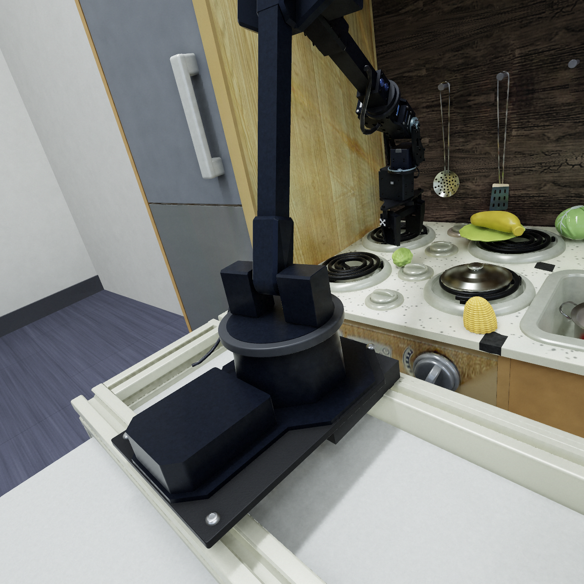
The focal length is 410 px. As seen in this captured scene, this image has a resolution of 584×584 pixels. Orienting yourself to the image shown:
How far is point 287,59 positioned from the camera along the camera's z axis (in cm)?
34.1

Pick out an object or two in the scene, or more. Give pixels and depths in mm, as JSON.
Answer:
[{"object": "silver pot lid", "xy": [464, 273], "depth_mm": 548}, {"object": "freezer door", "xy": [180, 134], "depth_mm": 648}, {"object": "slotted kitchen utensil", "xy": [505, 186], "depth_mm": 710}, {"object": "yellow banana", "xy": [510, 225], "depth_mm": 645}]

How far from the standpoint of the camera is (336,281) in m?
0.667

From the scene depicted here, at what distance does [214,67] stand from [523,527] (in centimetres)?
59.1

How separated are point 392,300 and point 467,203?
350 millimetres

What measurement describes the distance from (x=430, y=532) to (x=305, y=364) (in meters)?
0.155

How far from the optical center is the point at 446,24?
0.681m

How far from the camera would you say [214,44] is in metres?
0.522

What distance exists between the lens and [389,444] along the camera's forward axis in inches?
15.09

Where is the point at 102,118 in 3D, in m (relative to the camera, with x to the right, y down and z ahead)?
(-0.771, -0.708, 1.661)

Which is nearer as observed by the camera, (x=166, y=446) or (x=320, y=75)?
(x=166, y=446)

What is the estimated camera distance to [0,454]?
1313 millimetres

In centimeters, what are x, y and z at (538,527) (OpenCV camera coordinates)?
(17.7, 16.9, 29.2)

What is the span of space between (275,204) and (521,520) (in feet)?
1.004

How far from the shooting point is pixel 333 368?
1.198 ft

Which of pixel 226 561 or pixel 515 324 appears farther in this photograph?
pixel 515 324

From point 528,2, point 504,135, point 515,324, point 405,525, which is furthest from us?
point 504,135

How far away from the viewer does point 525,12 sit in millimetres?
609
